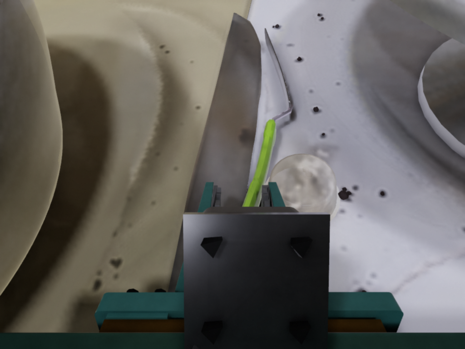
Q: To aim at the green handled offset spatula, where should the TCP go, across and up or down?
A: Right by 14 mm, up by 9 mm.
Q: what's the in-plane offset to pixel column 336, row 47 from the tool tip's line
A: Right by 83 mm, up by 66 mm.
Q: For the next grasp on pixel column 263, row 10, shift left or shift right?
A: Right.
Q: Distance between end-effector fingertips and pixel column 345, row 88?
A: ~130 mm.
